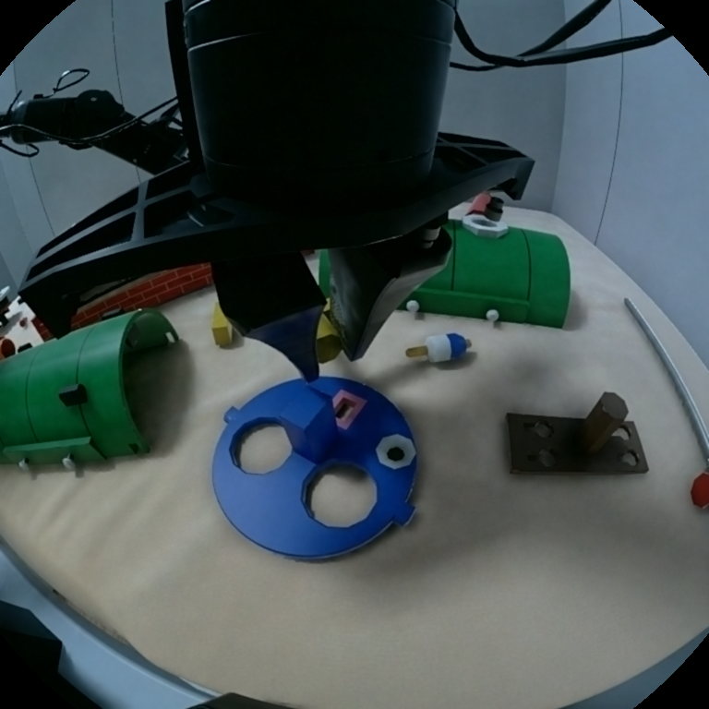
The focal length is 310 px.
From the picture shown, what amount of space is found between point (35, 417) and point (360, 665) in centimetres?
23.2

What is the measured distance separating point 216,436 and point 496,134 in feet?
1.859

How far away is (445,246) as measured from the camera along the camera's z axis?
0.268 ft

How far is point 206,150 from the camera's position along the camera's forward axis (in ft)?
0.161

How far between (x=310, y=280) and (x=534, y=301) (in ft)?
0.643

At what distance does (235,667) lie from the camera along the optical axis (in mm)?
72

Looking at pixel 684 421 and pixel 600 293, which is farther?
pixel 600 293

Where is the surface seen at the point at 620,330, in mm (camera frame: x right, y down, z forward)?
(238, -22, 206)

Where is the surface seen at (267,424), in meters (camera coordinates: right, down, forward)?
(-0.049, 0.039, 0.165)

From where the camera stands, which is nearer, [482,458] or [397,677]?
[397,677]

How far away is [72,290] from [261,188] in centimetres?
4.9

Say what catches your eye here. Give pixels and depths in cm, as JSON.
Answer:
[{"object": "green curved shell", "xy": [76, 390], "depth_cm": 12.4}, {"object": "brown slotted plate", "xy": [590, 438], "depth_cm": 12.0}, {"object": "long thin rod", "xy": [678, 381], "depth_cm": 14.4}, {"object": "white blue barrel", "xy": [457, 344], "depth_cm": 18.3}]

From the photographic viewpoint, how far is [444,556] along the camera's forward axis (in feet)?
0.354

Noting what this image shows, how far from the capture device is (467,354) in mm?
196

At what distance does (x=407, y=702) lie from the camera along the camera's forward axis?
0.061m

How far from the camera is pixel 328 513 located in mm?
127

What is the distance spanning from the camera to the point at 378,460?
0.457 feet

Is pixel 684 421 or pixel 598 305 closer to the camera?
pixel 684 421
